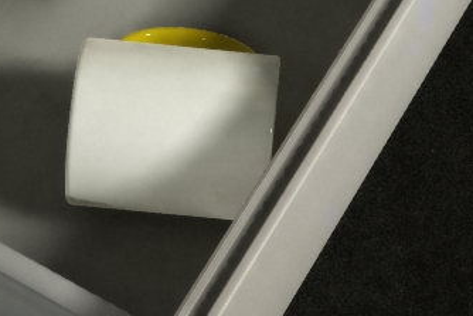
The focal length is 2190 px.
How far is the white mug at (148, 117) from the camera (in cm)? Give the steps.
Real size ≈ 9.5 cm
Edges: (69, 110), (273, 130)
Size in the image = √((273 - 69)² + (130 - 110)²) = 205 px
Distance from the camera = focal length · real size / size in the image = 2190 · 9.5 / 205 = 101.5 cm
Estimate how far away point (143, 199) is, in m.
1.04
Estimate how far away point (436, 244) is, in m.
1.85
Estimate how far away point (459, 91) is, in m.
1.93
